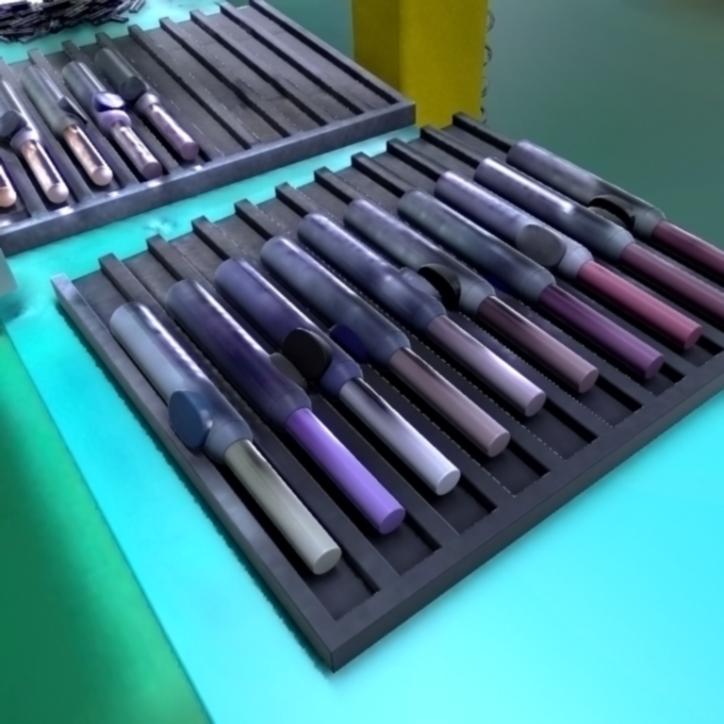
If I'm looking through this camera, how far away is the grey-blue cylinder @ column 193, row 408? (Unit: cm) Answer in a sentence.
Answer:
From the viewpoint of this photo, the grey-blue cylinder @ column 193, row 408 is 40.9 centimeters away.
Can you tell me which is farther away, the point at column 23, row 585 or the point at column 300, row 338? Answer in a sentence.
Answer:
Measured from the camera, the farther of the point at column 23, row 585 and the point at column 300, row 338 is the point at column 300, row 338.
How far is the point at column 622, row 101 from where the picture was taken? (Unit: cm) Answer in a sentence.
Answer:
Along the camera's viewing axis, the point at column 622, row 101 is 230.6 centimeters out.
